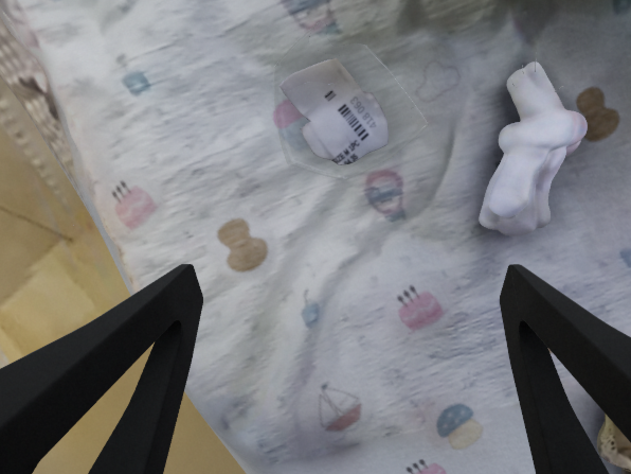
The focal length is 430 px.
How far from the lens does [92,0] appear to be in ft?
0.700

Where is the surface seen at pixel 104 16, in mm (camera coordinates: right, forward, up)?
(-98, 212, 103)

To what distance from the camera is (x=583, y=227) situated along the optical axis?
206mm

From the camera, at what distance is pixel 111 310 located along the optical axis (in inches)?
3.62

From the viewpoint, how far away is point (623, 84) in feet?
0.663

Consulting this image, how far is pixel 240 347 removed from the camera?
0.707ft

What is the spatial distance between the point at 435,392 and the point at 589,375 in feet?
0.505

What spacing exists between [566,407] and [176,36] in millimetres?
200

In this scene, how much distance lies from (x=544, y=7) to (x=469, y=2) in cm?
3.8

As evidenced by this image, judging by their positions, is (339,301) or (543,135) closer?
(543,135)

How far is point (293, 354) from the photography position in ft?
0.703

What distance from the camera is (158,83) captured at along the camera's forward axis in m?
0.200

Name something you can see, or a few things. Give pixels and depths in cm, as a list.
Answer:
- small clear plastic bag [346,138]: 19.9 cm

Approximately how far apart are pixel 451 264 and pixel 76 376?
0.174 metres

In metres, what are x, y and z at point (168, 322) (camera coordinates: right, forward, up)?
(-0.033, 0.104, -0.020)

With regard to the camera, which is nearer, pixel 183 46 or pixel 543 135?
pixel 543 135

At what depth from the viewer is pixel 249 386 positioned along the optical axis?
0.712 ft

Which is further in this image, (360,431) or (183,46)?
(360,431)
